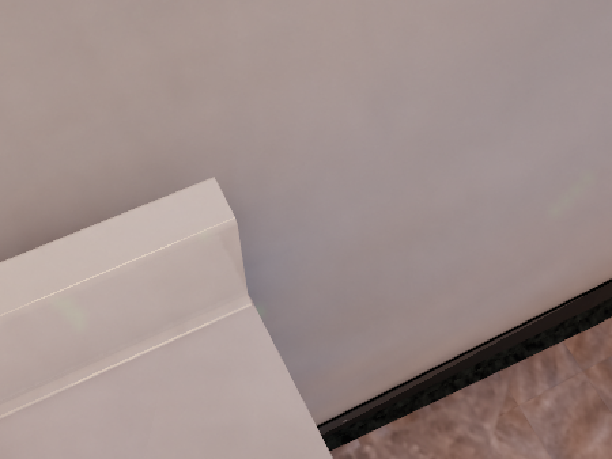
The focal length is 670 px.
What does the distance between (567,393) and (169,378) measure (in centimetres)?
101.1

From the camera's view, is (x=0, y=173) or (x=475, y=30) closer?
(x=0, y=173)

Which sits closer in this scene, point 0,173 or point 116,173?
point 0,173

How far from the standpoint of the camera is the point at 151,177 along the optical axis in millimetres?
224

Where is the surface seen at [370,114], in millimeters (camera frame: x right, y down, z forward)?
(25, -44, 258)

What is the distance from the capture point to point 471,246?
0.496 meters

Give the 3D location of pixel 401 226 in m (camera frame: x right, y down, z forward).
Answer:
(0.055, -0.002, 0.384)

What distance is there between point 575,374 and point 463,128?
946mm

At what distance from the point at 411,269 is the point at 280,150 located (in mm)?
246

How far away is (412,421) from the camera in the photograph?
1.074 meters

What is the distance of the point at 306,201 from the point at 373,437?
2.773ft

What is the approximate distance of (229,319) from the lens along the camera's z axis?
0.859 feet

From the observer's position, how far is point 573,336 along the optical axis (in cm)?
115.2

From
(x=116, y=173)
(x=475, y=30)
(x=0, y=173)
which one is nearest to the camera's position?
(x=0, y=173)

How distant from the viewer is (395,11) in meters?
0.211

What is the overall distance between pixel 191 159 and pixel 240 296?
0.063m

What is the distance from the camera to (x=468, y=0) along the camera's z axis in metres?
0.225

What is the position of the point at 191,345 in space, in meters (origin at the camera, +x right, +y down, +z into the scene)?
(-0.045, 0.045, 0.256)

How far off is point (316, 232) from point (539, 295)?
62.3cm

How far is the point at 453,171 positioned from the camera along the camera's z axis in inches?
13.79

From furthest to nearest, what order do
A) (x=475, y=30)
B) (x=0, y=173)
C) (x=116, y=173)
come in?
(x=475, y=30) → (x=116, y=173) → (x=0, y=173)

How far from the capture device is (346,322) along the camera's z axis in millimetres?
514
